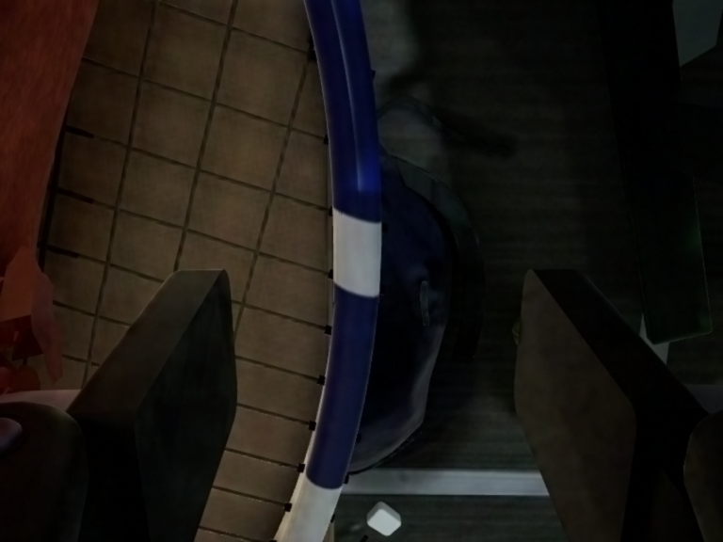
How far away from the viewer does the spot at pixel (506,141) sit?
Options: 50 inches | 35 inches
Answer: 35 inches
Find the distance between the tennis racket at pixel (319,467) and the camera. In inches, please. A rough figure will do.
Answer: 6 inches
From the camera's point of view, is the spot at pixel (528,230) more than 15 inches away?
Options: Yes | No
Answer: Yes
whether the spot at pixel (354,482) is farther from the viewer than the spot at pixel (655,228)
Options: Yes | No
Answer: Yes
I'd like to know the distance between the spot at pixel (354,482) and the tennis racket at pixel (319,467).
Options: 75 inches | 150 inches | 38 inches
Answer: 38 inches
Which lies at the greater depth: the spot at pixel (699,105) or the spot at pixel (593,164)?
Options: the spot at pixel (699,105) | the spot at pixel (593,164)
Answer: the spot at pixel (593,164)
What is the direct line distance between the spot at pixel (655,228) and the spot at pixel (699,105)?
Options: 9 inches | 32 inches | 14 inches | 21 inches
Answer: 9 inches
